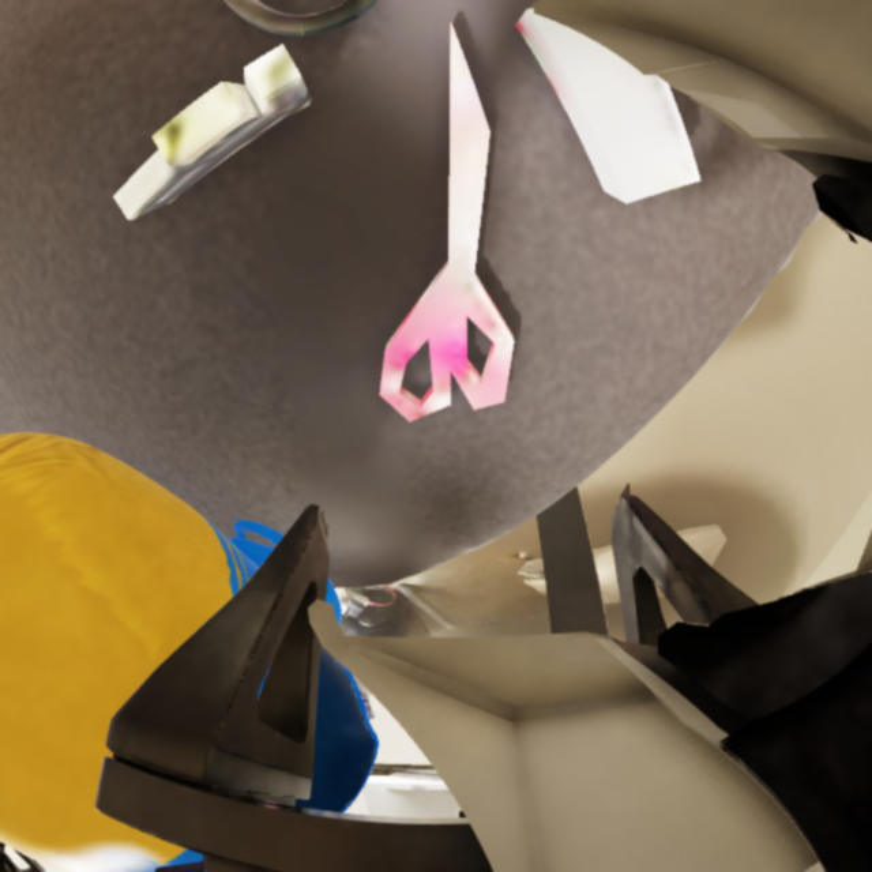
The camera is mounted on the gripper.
depth of the pink handled scissors @ [459, 282] ... 0.150 m
the grey ring @ [290, 25] left/right from fingers ... left by 0.056 m
the spot at [677, 136] left-right relation to gripper ... right
the spot at [542, 40] depth along approach from the jaw tips ... 0.066 m
the pink handled scissors @ [459, 282] side-to-side offset from the jaws ... left by 0.002 m
measured fingertip distance to the spot at [630, 121] ... 0.123 m
the spot at [542, 40] left or right of hand ... right
